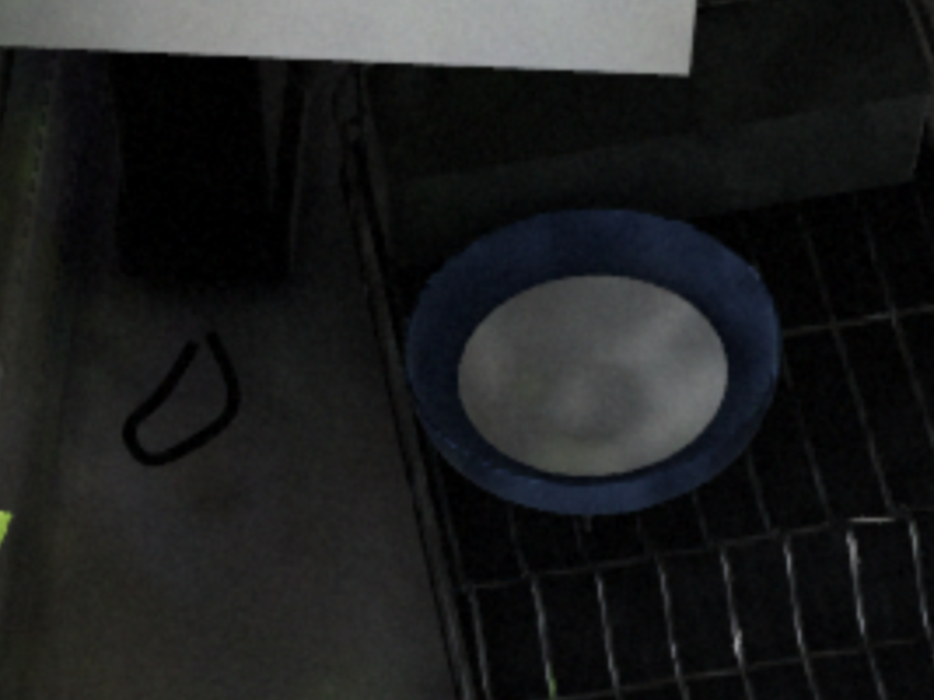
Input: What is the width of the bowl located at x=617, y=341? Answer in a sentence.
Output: It measures about 0.13 metres.
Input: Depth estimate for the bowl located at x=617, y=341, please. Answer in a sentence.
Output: It's 1.67 metres away.
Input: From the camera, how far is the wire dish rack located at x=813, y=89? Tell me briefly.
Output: About 1.67 metres.
